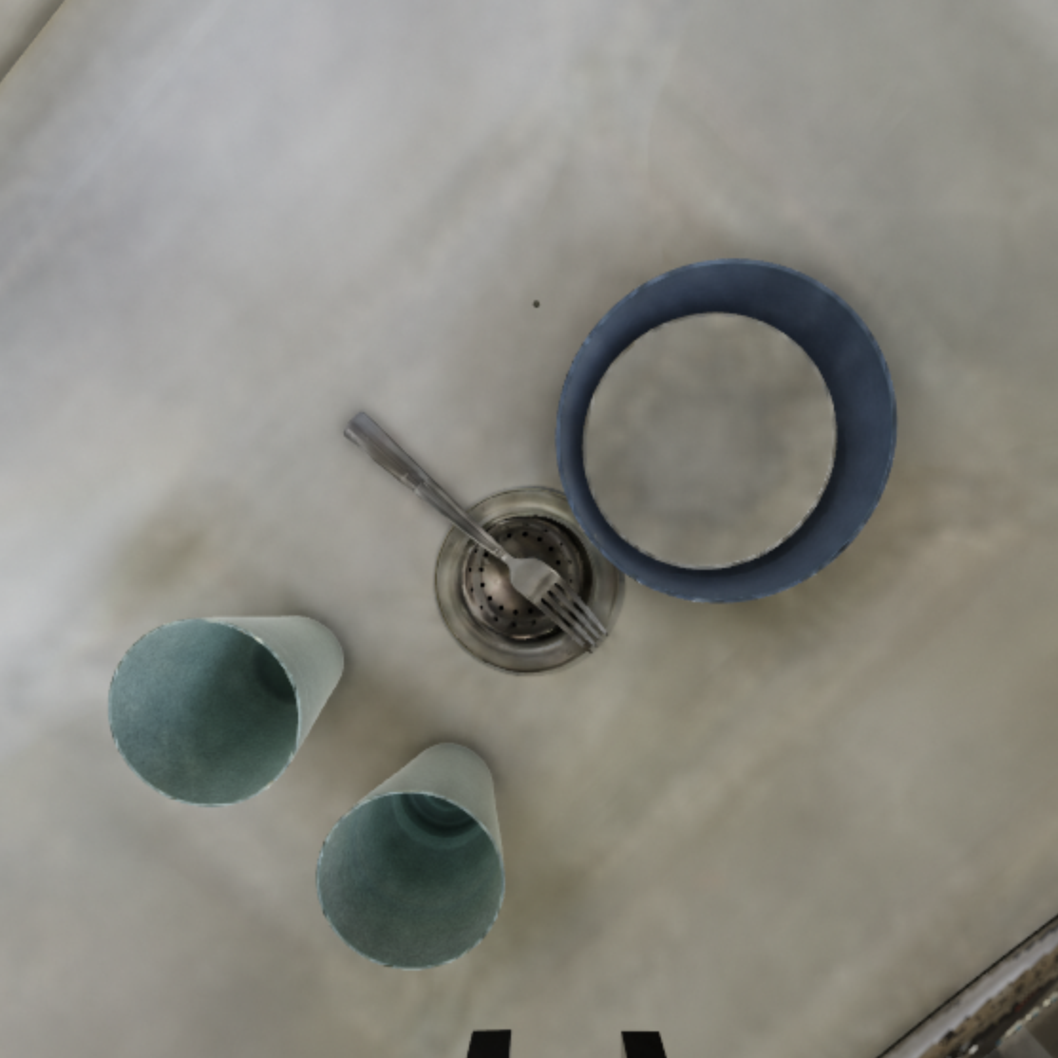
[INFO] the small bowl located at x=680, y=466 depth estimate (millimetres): 415
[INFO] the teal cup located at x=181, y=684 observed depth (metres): 0.371
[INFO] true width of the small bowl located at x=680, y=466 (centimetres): 13.6
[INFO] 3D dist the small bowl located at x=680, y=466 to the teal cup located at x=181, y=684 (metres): 0.302
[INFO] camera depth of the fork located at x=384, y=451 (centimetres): 42.2
